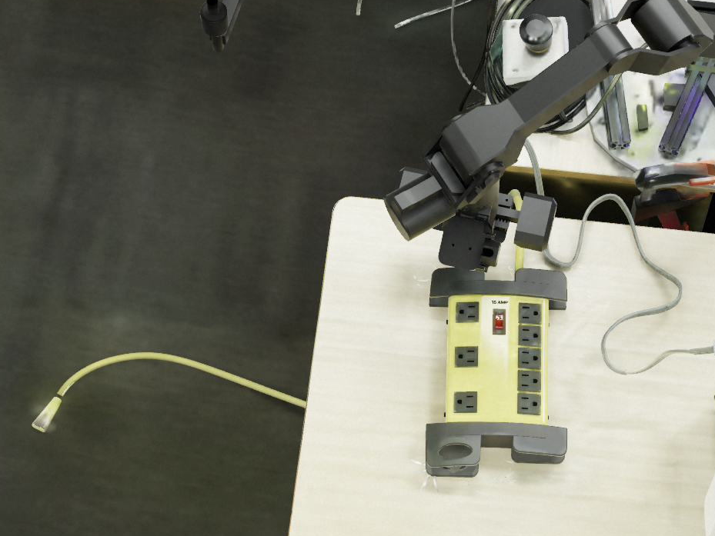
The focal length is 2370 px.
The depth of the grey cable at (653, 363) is 2.70 meters.
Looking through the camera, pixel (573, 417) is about 2.77 meters away.
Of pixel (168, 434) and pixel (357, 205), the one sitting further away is pixel (168, 434).
